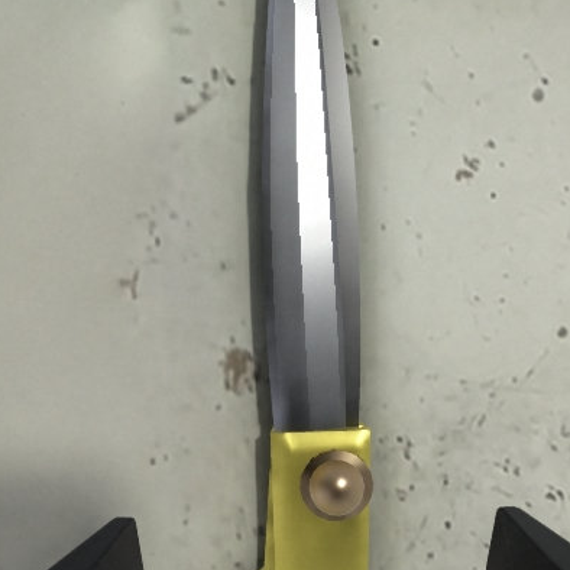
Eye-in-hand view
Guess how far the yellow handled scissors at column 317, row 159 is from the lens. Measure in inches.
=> About 5.3 in
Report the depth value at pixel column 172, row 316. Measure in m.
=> About 0.148 m
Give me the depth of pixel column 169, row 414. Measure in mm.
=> About 148 mm
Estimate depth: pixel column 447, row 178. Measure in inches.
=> About 5.7 in
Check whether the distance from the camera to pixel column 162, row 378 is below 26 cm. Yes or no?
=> Yes
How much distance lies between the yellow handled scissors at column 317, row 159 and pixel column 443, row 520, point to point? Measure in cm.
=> About 9.3 cm
